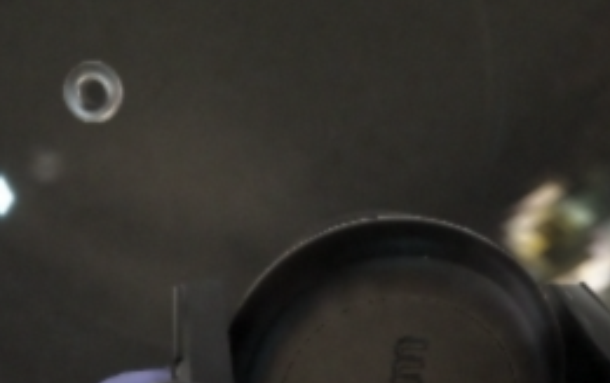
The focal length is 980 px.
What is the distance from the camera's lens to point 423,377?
14.7 centimetres

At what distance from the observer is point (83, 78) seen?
166mm

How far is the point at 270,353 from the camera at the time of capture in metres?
0.144

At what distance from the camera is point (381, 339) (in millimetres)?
145

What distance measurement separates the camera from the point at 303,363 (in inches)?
5.69

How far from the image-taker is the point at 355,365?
0.145 metres

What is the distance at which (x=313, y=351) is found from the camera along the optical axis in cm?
14.4

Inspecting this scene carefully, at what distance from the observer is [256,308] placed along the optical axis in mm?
145

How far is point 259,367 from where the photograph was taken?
145 mm
